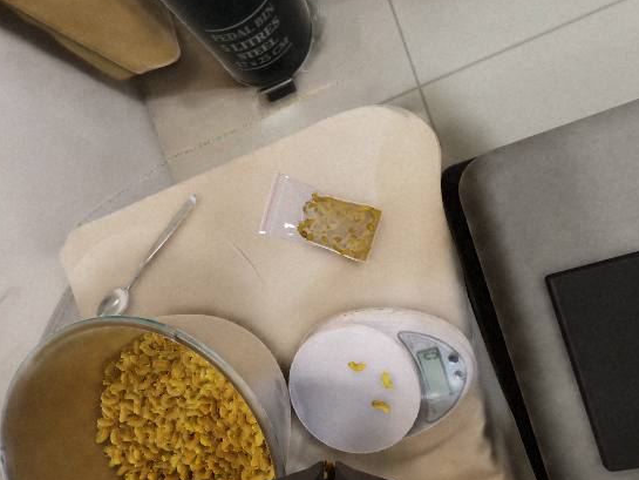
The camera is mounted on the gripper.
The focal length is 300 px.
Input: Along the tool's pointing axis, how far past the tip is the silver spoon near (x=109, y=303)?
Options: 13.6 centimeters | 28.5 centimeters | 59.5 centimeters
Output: 13.6 centimeters
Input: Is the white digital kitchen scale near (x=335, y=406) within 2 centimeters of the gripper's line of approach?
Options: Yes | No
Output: Yes
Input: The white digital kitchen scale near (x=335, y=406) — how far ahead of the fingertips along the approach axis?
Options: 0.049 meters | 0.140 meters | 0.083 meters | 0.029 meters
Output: 0.083 meters
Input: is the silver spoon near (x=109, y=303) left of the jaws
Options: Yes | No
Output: Yes
